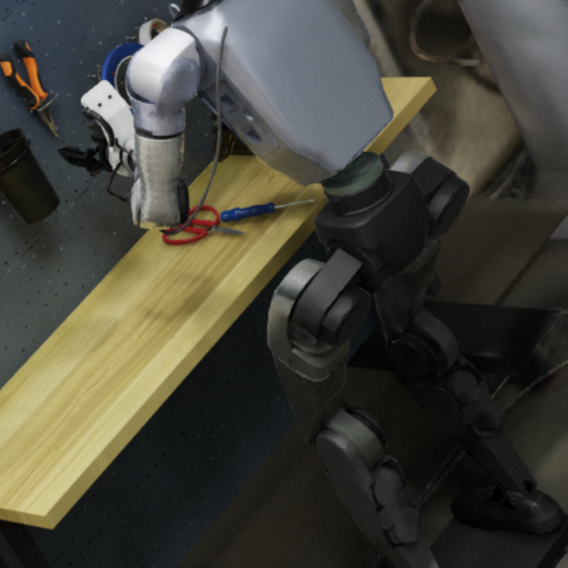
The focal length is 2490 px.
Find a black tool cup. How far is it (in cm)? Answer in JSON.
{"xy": [28, 194], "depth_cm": 358.1}
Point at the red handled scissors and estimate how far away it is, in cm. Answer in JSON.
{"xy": [201, 233], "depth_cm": 377.2}
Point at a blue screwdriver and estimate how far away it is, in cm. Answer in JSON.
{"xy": [256, 211], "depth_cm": 374.1}
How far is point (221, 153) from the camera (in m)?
3.69
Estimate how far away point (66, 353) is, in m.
3.69
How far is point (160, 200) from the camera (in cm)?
326.4
